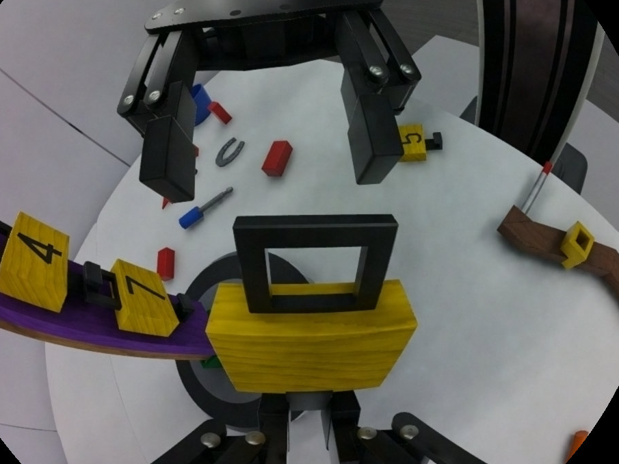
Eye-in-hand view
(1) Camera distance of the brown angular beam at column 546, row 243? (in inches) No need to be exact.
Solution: About 5 inches
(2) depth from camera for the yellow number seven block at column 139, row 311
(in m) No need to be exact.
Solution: About 0.09 metres
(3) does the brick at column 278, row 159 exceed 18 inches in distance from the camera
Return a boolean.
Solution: False
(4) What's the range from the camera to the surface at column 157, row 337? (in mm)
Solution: About 101 millimetres
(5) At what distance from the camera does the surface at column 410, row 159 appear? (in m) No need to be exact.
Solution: About 0.21 metres
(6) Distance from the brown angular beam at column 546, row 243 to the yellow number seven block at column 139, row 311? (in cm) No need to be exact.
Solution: About 24 centimetres
